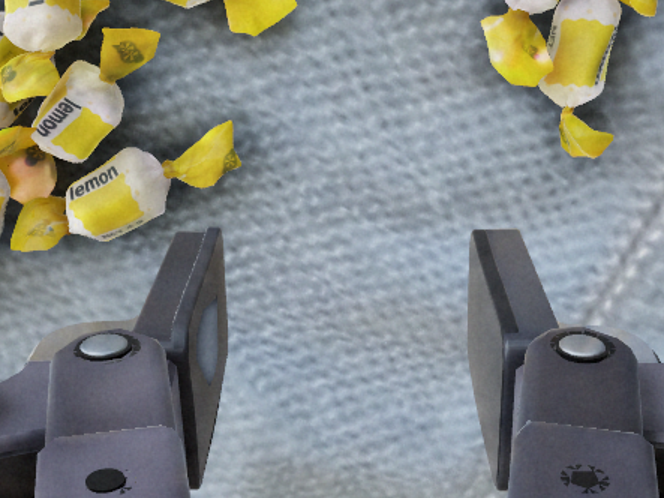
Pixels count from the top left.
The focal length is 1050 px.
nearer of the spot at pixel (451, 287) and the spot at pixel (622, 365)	The spot at pixel (622, 365)
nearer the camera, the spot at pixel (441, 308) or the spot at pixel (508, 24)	The spot at pixel (508, 24)
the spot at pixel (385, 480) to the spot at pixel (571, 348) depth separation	17.5 centimeters
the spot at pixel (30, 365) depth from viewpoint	11.9 centimeters
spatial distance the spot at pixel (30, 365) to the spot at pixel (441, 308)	16.3 centimeters
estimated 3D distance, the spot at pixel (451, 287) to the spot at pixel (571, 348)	15.7 centimeters
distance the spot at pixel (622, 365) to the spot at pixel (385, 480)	18.5 centimeters
